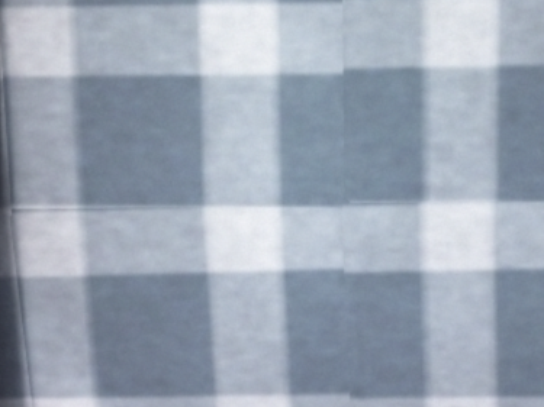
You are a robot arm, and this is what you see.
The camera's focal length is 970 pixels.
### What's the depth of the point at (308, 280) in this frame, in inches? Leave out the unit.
7.7

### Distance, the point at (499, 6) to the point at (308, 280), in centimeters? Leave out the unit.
6.5

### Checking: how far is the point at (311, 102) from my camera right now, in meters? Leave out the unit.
0.189

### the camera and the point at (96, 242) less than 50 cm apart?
yes

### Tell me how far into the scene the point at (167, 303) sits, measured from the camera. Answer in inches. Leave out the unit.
7.9

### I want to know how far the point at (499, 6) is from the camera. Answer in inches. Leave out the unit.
7.2

